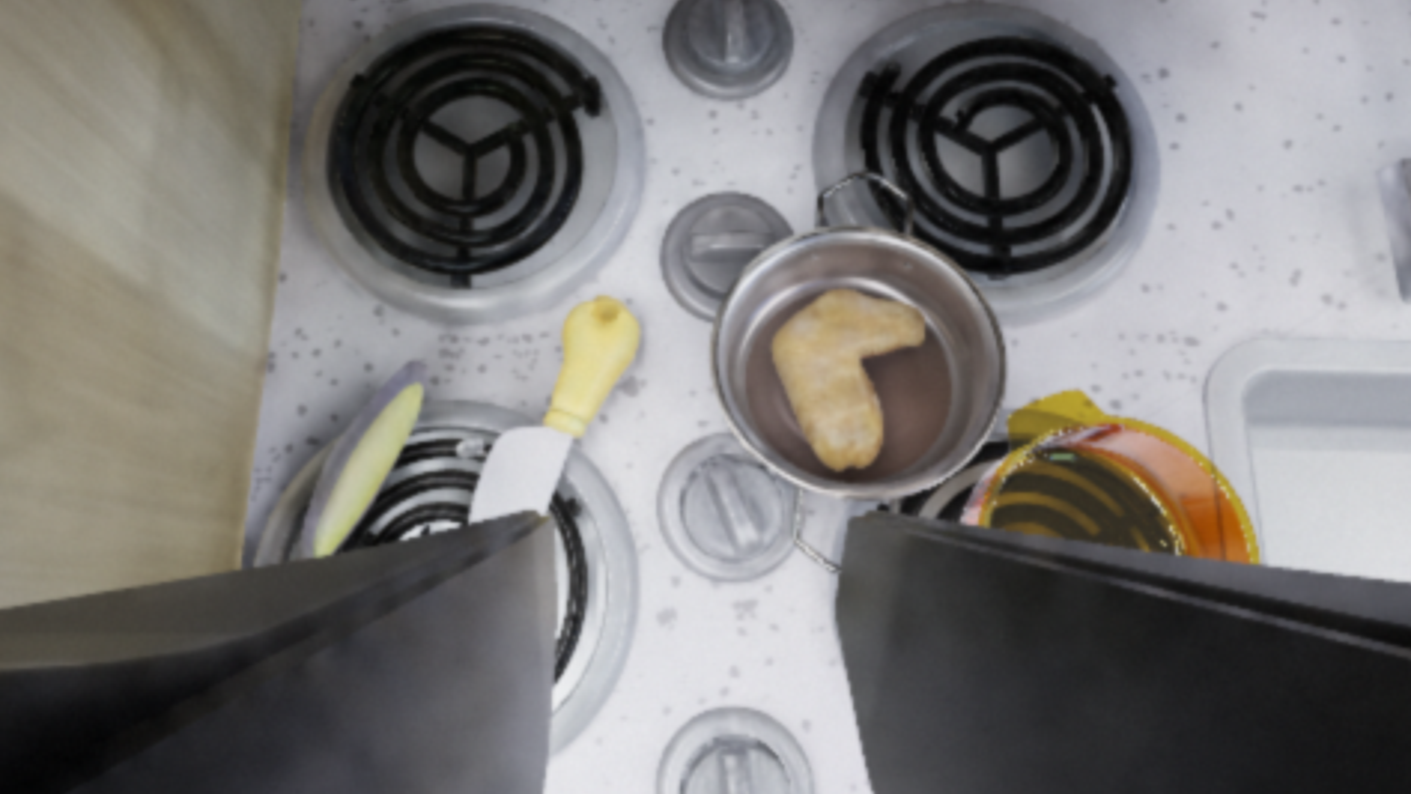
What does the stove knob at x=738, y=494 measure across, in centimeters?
roughly 3.6 centimeters
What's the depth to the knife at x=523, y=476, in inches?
roughly 14.6 inches
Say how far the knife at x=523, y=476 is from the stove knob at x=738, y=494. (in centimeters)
roughly 7.5 centimeters
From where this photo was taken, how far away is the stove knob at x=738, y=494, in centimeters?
roughly 36.9 centimeters
